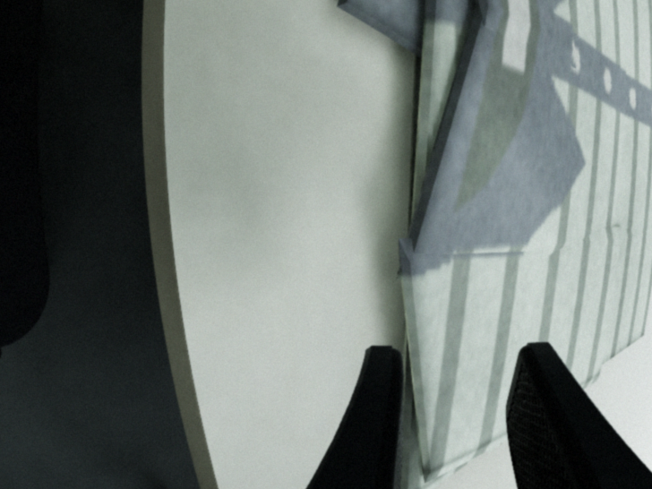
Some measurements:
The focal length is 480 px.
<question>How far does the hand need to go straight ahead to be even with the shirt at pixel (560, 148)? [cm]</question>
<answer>8.7 centimetres</answer>
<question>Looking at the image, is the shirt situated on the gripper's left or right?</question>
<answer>right</answer>
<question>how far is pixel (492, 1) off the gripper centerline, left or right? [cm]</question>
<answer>right: 1.4 centimetres</answer>
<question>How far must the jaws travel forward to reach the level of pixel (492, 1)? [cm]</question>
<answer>7.1 centimetres</answer>
